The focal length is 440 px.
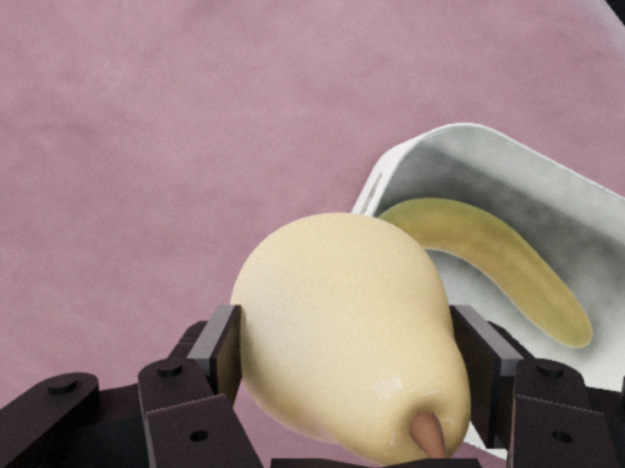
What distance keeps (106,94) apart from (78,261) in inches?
5.09

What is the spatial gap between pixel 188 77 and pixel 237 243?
0.415 ft

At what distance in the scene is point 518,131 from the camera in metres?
0.325

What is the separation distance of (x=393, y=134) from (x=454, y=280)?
12.3 cm

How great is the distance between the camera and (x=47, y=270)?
0.343 meters

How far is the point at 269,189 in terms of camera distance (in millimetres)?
332

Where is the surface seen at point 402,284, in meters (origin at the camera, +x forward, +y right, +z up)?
(0.112, 0.023, -0.013)

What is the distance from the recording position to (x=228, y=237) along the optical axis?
339mm

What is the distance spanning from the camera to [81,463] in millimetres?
80

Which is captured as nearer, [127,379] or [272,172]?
[272,172]

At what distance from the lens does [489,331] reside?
0.360 ft

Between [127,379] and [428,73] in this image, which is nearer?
[428,73]

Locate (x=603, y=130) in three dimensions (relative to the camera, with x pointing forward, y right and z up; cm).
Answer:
(32.5, 21.5, 7.7)

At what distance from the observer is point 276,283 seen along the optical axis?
121 millimetres

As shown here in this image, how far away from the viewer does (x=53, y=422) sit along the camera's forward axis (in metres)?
0.071

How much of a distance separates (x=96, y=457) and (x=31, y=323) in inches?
12.96

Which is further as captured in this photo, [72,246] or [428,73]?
[72,246]
